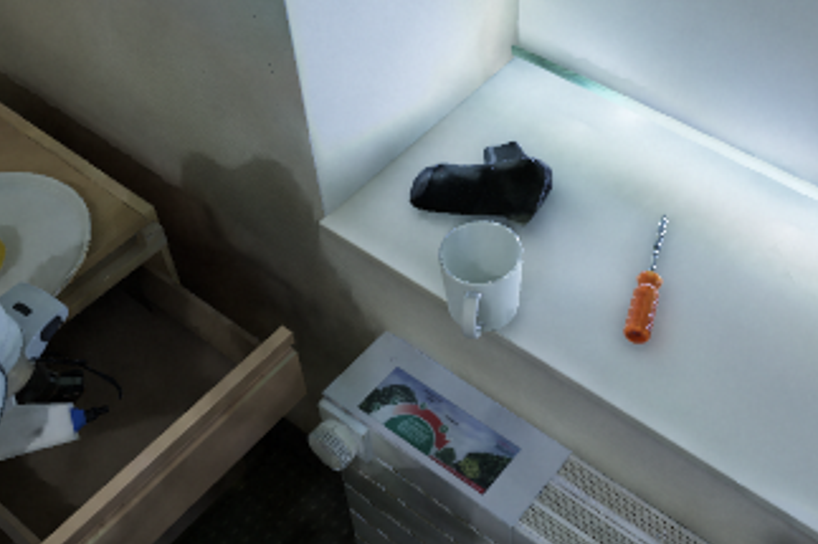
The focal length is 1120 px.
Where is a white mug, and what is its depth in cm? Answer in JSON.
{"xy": [472, 289], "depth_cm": 119.9}
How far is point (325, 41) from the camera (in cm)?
125.9
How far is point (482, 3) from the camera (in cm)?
150.2
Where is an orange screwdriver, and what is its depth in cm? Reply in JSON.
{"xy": [649, 294], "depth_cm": 127.4}
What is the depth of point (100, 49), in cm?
153.6
